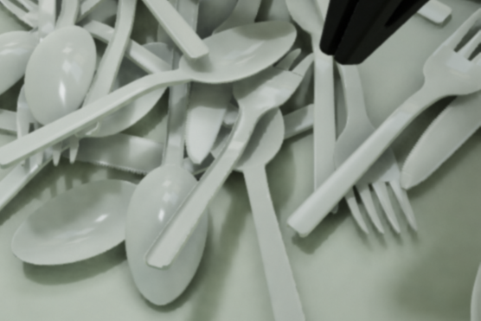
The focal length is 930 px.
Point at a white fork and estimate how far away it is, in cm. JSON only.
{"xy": [449, 66], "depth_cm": 38.9}
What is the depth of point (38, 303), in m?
0.347
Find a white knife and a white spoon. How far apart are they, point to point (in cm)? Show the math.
White knife: pixel (201, 109), depth ≈ 37.0 cm
White spoon: pixel (54, 90), depth ≈ 36.0 cm
Gap in the image plane ≈ 5.8 cm
Depth gap = 37.0 - 36.0 = 1.0 cm
Distance = √(gap in the image plane² + depth gap²) = √(5.8² + 1.0²) = 5.9 cm
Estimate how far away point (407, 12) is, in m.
0.262
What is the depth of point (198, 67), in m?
0.375
